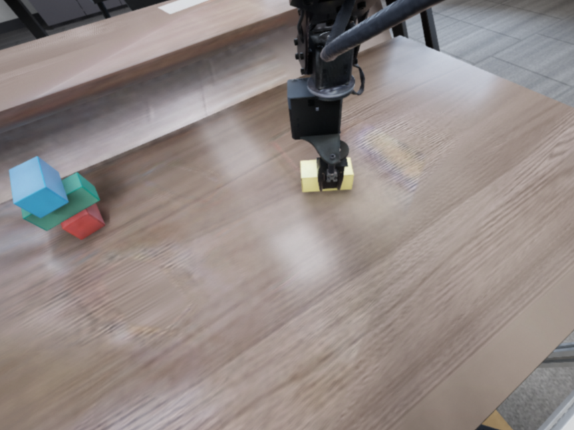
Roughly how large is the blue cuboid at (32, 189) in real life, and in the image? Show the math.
Real size ≈ 5.3 cm
Opposite edges: (12, 200), (60, 176)
Size in pixels = √((60 − 12)² + (200 − 176)²) = 54 px
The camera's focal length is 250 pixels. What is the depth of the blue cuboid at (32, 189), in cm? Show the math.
Depth = focal length × real size / size in pixels = 250 × 5.3 / 54 = 24.5 cm
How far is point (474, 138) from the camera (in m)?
0.34
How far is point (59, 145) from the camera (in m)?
0.38
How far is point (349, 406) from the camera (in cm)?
18.9
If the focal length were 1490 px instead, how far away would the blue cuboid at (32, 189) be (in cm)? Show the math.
Depth = focal length × real size / size in pixels = 1490 × 5.3 / 54 = 146.2 cm
